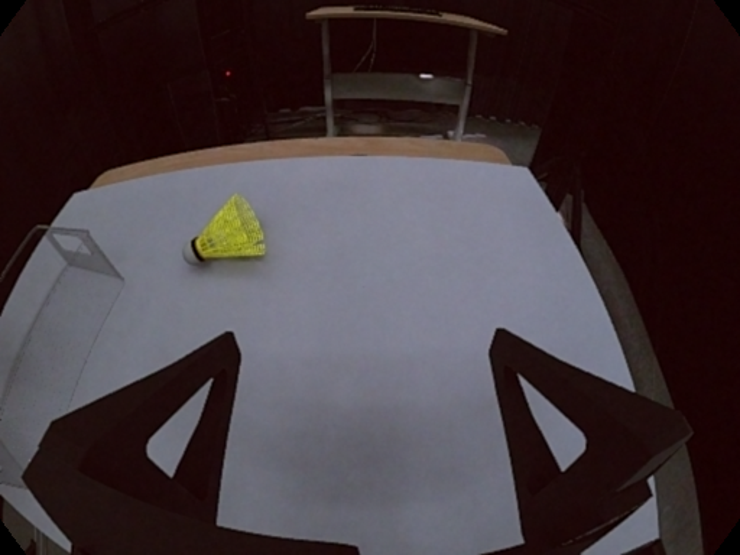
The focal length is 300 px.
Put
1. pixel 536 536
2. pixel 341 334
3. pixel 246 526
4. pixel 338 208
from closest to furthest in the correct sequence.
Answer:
pixel 536 536
pixel 246 526
pixel 341 334
pixel 338 208

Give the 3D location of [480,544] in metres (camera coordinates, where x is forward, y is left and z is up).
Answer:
(0.136, -0.073, -0.175)

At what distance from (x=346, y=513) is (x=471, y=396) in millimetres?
120

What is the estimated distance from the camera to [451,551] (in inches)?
5.30

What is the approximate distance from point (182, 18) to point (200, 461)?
5.364 feet

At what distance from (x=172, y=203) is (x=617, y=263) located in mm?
1636

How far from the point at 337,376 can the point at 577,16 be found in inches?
60.89

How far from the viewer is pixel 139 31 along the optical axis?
0.744 metres

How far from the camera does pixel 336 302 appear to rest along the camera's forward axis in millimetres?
248

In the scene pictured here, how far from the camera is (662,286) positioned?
0.826 meters

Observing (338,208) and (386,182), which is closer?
(338,208)

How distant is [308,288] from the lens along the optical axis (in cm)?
25.6

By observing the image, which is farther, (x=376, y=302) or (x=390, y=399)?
(x=376, y=302)

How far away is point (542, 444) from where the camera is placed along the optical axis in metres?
0.082

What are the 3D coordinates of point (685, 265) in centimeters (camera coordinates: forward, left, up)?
(70.2, -119.2, 4.6)

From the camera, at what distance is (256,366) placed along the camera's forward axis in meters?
0.212

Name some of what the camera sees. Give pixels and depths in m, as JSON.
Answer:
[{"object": "yellow shuttlecock", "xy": [194, 249], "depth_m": 0.249}]

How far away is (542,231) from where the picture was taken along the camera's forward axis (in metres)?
0.311
